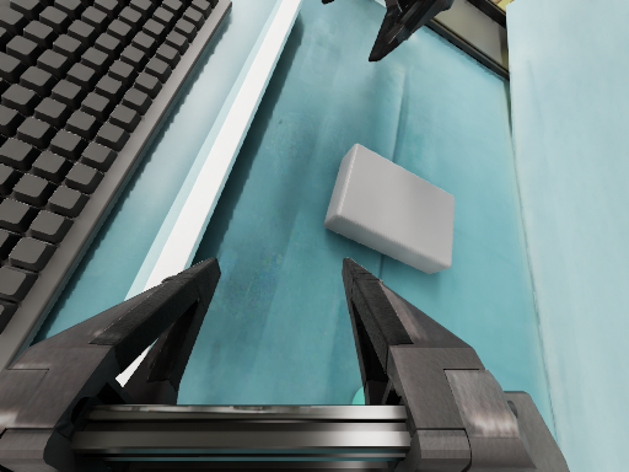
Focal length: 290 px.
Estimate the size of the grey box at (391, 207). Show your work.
Real span: about 13.2 cm
Edge pixels: (335, 182), (453, 235)
Span in pixels = sqrt((453 - 335)^2 + (235 - 182)^2) = 129 px
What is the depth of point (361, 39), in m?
0.401
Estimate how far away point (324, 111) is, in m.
0.331
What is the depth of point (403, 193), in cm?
29.2
